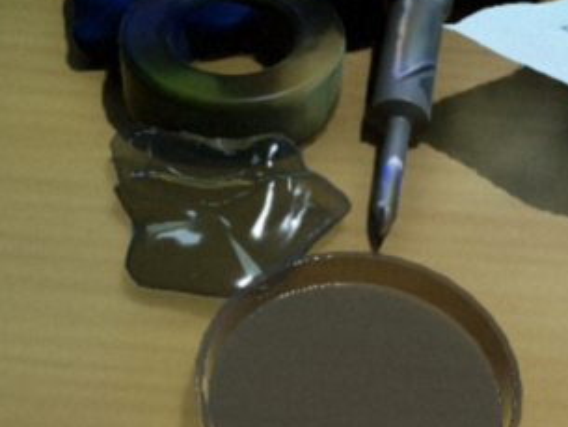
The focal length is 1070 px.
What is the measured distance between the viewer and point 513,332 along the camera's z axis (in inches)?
7.35

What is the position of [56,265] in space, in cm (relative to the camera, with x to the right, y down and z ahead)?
(-4.1, 0.9, 19.4)

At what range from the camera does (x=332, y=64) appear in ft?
0.689

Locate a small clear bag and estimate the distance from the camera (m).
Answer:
[205, 213], 0.192 m

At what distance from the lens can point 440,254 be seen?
19.8 centimetres

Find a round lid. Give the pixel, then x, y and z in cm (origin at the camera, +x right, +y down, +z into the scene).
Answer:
[397,379], at (1.9, 2.7, 17.7)

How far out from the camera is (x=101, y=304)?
0.188 metres

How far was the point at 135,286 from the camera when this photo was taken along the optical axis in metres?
0.191

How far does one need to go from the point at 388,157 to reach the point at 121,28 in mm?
60

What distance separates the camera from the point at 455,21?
24.7cm

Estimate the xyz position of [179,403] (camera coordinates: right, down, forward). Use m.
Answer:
(-0.017, 0.031, 0.175)

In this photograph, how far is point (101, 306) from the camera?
0.188 meters

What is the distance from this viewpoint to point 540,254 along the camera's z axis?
199 millimetres

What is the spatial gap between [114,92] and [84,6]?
1.9cm

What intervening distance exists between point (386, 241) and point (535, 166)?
0.124ft
